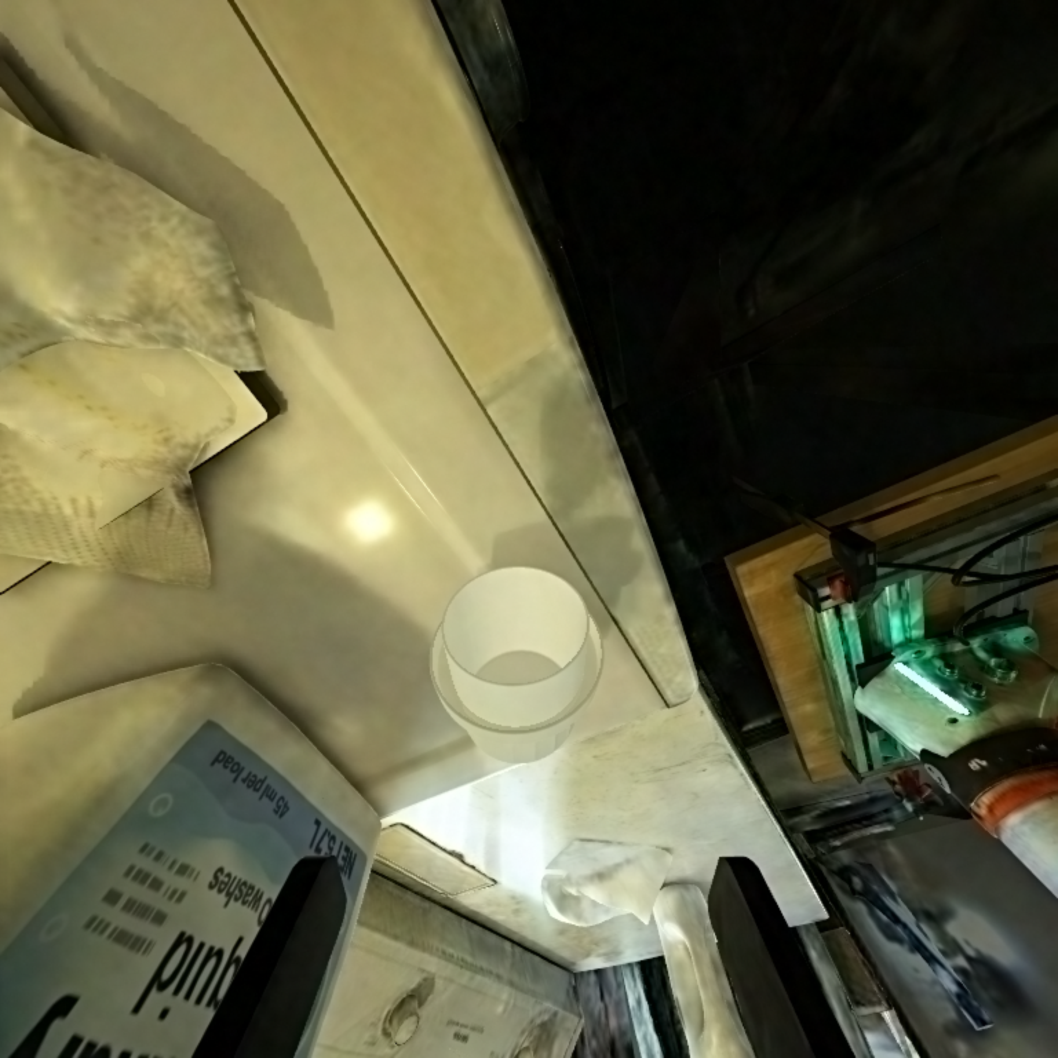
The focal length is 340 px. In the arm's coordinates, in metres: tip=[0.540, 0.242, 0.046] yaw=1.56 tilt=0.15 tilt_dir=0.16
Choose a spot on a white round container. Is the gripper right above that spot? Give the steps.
White round container: pixel (535, 667)
Spot straight below the gripper: (524, 708)
Gap right in the image ≈ 0.006 m
Gap up in the image ≈ -0.041 m (measured parallel to the ground, though from here the point appears above the landing spot)
Image right, in the arm's axes = (cos(yaw), sin(yaw)) = (cos(1.56), sin(1.56)) = (0.011, 1.000)
Image up, in the arm's axes = (-sin(yaw), cos(yaw)) = (-1.000, 0.011)
Move = gap right × image right + gap up × image up = 0.006 × (0.011, 1.000) + (-0.041) × (-1.000, 0.011) = (0.041, 0.006) m
Goal = tip + move = (0.540, 0.242) + (0.041, 0.006) = (0.581, 0.248) m
Length of the move = √(0.041² + 0.006²) = 0.041 m
Lined up (within 0.02 m)? 0.041 ≥ 0.02, so no
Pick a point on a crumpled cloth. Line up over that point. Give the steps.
Crumpled cloth: pixel (120, 288)
Spot straight below the gripper: (524, 708)
Gap right in the image ≈ -0.105 m
Gap up in the image ≈ 0.125 m
Image right, in the arm's axes = (cos(yaw), sin(yaw)) = (cos(1.56), sin(1.56)) = (0.011, 1.000)
Image up, in the arm's axes = (-sin(yaw), cos(yaw)) = (-1.000, 0.011)
Move = gap right × image right + gap up × image up = -0.105 × (0.011, 1.000) + 0.125 × (-1.000, 0.011) = (-0.126, -0.104) m
Goal = tip + move = (0.540, 0.242) + (-0.126, -0.104) = (0.414, 0.138) m
Length of the move = √((-0.126)² + (-0.104)²) = 0.163 m
Lined up already (within 0.02 m)? 0.163 ≥ 0.02, so no
